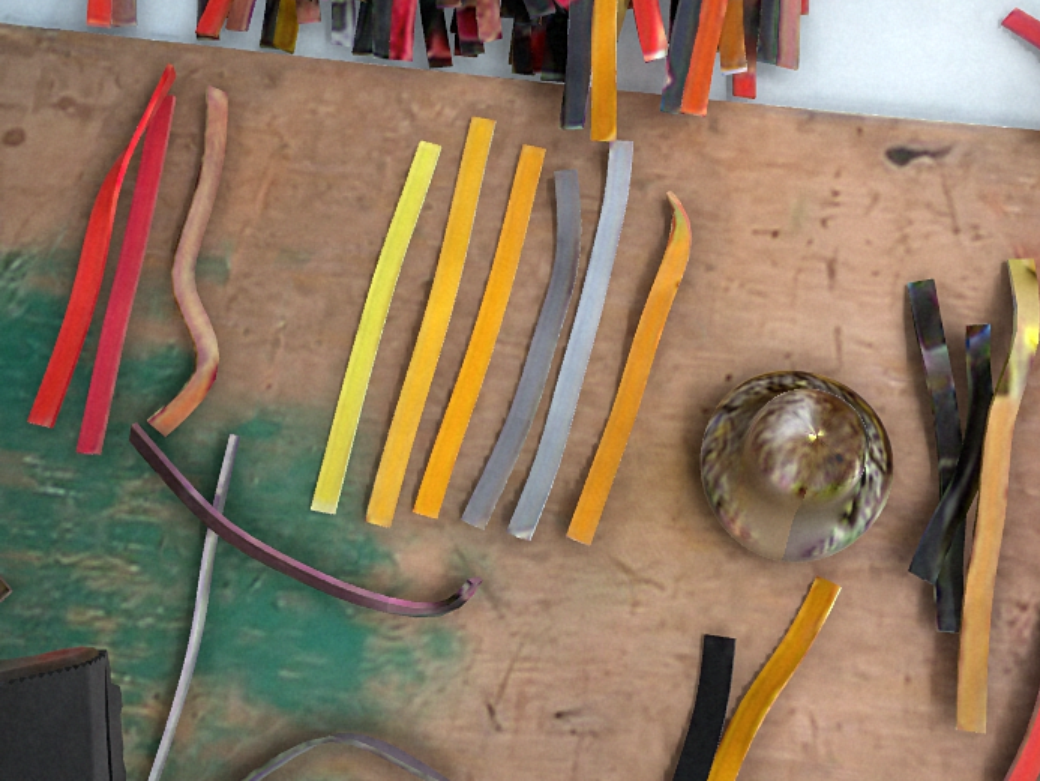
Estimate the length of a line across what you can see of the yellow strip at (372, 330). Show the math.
Real size ≈ 13.9 cm
Edges: (320, 512), (427, 142)
Size in the image = √((427 − 320)² + (512 − 142)²) = 385 px
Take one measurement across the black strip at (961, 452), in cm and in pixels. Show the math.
Real size ≈ 8.7 cm
Edges: (930, 584), (990, 332)
Size in the image = √((990 − 930)² + (584 − 332)²) = 259 px
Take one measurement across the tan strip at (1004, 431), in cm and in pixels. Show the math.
Real size ≈ 16.0 cm
Edges: (964, 729), (1028, 258)
Size in the image = √((1028 − 964)² + (729 − 258)²) = 475 px
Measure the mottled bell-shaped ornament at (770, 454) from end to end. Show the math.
Real size ≈ 6.2 cm
Edges: (708, 423), (882, 510)
Size in the image = √((882 − 708)² + (510 − 423)²) = 195 px
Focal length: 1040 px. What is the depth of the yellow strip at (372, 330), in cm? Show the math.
Distance from the camera = focal length × real size / size in the image = 1040 × 13.9 / 385 = 37.5 cm
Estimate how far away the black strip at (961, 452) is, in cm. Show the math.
Distance from the camera = focal length × real size / size in the image = 1040 × 8.7 / 259 = 34.9 cm
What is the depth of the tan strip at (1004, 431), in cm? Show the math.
Distance from the camera = focal length × real size / size in the image = 1040 × 16.0 / 475 = 35.0 cm
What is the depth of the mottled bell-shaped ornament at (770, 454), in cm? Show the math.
Distance from the camera = focal length × real size / size in the image = 1040 × 6.2 / 195 = 33.1 cm
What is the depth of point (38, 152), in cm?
39.0
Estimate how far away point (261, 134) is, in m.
0.390
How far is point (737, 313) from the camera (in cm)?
36.7
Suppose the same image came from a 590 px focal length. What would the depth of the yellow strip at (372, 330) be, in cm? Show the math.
Distance from the camera = focal length × real size / size in the image = 590 × 13.9 / 385 = 21.3 cm
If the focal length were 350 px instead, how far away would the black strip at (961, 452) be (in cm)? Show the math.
Distance from the camera = focal length × real size / size in the image = 350 × 8.7 / 259 = 11.8 cm
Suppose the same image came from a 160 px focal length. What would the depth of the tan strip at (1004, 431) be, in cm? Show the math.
Distance from the camera = focal length × real size / size in the image = 160 × 16.0 / 475 = 5.4 cm
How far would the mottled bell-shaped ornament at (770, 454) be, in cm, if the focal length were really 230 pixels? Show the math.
Distance from the camera = focal length × real size / size in the image = 230 × 6.2 / 195 = 7.3 cm
